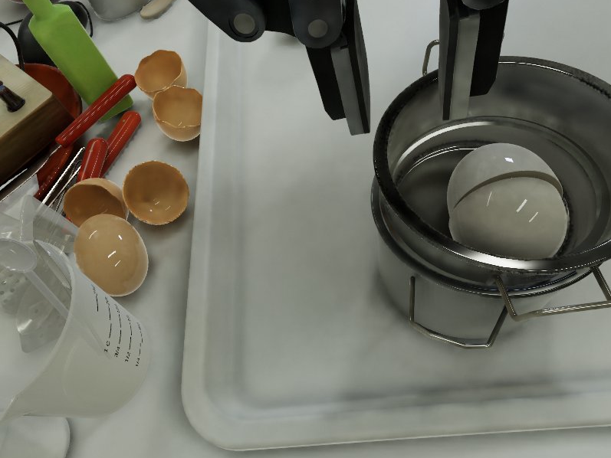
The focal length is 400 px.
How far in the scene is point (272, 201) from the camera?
0.928 ft

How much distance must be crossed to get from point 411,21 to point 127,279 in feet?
1.02

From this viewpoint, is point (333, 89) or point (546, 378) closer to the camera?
point (333, 89)

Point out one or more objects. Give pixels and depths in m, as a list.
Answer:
- measuring spoon (52, 263): 0.191 m
- steel pot (461, 318): 0.189 m
- green bottle (55, 25): 0.303 m

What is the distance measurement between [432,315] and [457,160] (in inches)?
3.07

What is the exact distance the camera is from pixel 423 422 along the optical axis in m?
0.17

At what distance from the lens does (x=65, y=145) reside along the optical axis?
1.063 ft

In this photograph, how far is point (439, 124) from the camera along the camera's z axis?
0.20 m

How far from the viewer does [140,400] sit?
0.23 m

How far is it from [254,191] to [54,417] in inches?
7.54

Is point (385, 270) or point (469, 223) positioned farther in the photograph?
point (385, 270)

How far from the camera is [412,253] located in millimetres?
169

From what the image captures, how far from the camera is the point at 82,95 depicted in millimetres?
347

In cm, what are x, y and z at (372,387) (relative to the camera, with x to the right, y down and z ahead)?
(3.4, 8.4, 20.7)

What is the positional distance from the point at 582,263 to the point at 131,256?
227 mm

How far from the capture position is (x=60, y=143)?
32.1 cm

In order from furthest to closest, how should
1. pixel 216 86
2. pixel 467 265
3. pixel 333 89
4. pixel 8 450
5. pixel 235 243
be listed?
pixel 216 86
pixel 235 243
pixel 8 450
pixel 467 265
pixel 333 89

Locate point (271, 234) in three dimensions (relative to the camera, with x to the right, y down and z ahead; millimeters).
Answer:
(-25, 5, 268)
